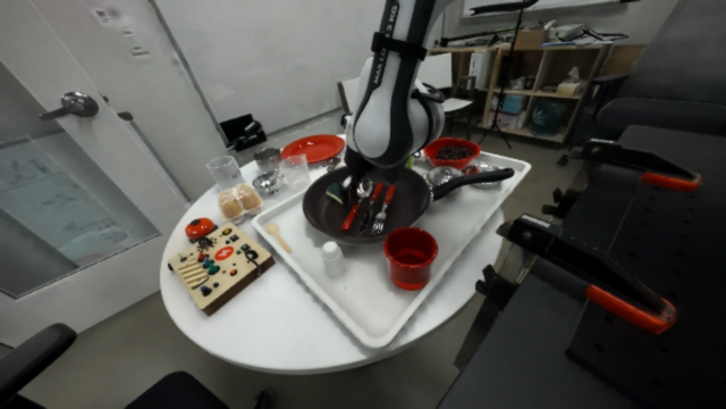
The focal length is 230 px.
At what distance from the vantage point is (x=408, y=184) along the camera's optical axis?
0.637 meters

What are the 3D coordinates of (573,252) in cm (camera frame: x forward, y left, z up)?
(17.4, -15.9, -3.6)

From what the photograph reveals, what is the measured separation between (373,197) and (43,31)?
1268mm

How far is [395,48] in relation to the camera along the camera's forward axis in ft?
0.892

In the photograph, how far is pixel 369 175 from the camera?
2.291 ft

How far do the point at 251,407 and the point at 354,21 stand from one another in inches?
93.56

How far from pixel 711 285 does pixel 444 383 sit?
0.959 meters

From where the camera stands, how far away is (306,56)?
1.616 m

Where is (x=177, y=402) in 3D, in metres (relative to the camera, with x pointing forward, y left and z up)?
(0.549, 0.443, -0.473)

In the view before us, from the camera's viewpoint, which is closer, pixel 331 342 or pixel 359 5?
pixel 331 342

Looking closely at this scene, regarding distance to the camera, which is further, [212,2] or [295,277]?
[212,2]

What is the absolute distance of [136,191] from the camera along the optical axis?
1119mm

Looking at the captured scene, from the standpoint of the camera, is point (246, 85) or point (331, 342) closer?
point (331, 342)

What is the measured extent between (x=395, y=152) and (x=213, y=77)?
4.867 ft

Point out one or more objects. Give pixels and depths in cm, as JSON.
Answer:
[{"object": "clear plastic measuring cup", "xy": [289, 165], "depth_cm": 73.6}, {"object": "black frying pan", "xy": [407, 211], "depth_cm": 57.5}, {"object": "wooden busy board", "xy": [227, 264], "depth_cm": 48.4}, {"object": "red cup", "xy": [407, 261], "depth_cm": 46.2}]

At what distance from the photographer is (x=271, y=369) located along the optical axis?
13.84 inches

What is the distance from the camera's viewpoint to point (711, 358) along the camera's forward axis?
138 millimetres

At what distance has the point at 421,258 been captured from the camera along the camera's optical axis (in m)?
0.462
